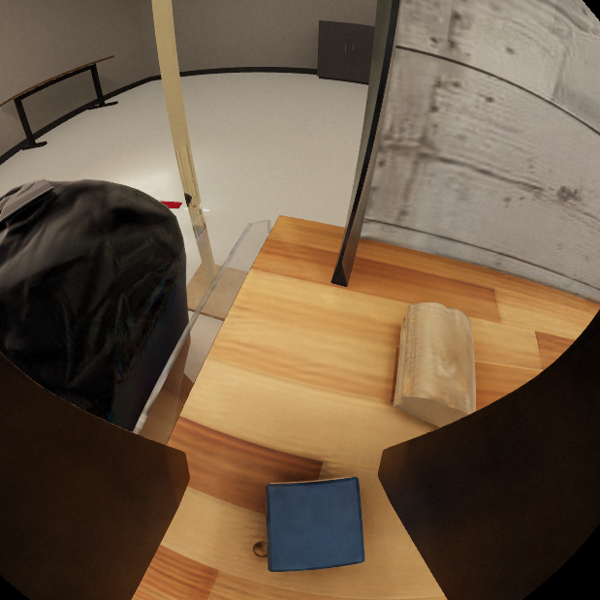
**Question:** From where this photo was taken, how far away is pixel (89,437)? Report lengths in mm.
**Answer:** 31mm

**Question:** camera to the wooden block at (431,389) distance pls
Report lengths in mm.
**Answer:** 97mm

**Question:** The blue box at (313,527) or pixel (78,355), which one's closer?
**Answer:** The blue box at (313,527)

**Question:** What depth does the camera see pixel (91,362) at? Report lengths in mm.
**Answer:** 195mm

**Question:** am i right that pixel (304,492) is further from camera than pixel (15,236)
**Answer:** No

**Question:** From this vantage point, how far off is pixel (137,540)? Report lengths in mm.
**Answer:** 37mm

